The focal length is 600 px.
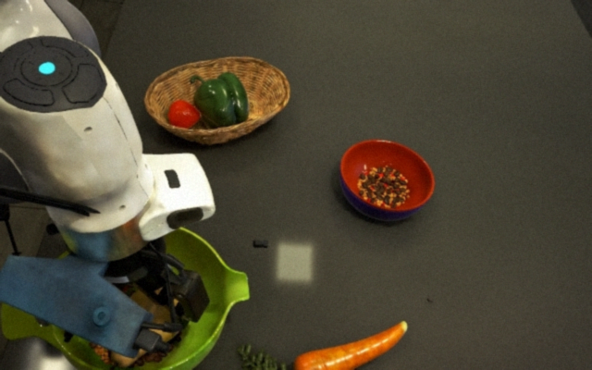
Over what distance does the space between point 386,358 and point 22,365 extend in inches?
16.08

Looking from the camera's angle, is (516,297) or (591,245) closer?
(516,297)

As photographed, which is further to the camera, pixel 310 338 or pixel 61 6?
pixel 310 338

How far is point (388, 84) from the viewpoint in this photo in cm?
107.9

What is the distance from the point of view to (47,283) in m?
0.489

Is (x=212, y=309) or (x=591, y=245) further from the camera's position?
(x=591, y=245)

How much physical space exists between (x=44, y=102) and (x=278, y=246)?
468 mm

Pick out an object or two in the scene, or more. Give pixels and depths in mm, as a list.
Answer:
- orange carrot (349,353): 664 mm
- purple bowl (351,197): 836 mm
- beans (387,200): 873 mm
- green pepper (224,102): 865 mm

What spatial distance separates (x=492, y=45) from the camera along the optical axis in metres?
1.214

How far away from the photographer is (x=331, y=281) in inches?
30.74

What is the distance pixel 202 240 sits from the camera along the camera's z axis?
0.682m

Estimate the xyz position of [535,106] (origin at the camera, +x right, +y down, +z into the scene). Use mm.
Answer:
(435, -142, 1097)

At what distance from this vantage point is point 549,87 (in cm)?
114.5

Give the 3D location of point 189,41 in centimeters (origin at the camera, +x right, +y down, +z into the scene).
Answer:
(-19.1, -25.7, 108.0)

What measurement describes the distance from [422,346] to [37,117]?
1.757ft

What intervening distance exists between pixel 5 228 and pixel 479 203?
148.9cm

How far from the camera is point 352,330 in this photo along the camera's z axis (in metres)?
0.737

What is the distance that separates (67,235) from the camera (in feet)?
1.577
